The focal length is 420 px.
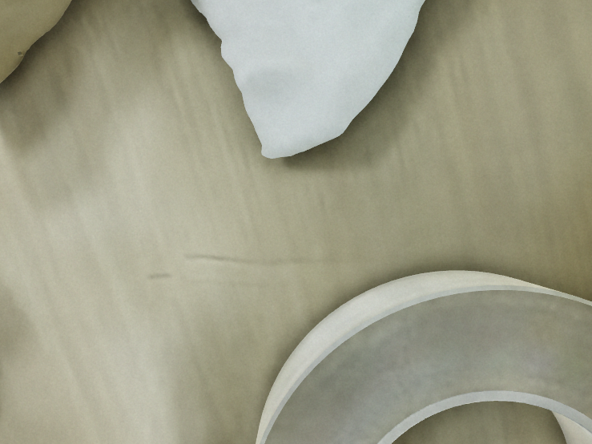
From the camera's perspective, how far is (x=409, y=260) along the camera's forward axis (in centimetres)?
12.8

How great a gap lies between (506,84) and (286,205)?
75 millimetres

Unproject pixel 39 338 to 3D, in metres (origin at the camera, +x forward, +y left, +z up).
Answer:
(0.130, 0.081, -0.037)

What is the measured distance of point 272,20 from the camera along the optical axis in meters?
0.11

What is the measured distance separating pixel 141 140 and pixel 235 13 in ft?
0.15

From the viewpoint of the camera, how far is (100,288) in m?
0.13

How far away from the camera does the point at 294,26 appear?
0.11 metres

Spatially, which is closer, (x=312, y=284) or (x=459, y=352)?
(x=459, y=352)

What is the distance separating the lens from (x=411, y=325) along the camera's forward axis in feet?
0.33

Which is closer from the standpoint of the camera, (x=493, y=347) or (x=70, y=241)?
(x=493, y=347)

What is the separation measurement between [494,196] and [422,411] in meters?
0.07

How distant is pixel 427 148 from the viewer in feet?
0.42

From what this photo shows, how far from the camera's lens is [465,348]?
0.10 m

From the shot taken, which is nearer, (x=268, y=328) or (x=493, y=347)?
(x=493, y=347)

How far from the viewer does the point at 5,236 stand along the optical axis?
129 mm

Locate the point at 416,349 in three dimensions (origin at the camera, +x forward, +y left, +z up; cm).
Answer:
(9.9, -2.9, -3.1)

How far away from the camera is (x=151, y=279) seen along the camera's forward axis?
129 millimetres

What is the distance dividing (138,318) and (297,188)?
0.210 ft

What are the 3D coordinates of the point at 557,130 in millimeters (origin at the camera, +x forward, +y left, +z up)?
(128, -78, 27)
